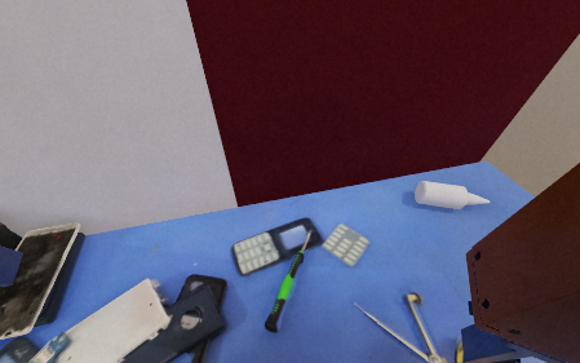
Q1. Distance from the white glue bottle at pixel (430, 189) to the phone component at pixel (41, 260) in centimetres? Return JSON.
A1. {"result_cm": 49.5}

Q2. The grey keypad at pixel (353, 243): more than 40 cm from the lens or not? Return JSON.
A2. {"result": false}

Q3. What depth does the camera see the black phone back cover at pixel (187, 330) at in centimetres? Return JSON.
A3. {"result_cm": 21.8}

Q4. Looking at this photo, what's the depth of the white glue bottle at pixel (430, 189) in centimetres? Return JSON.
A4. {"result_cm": 33.2}

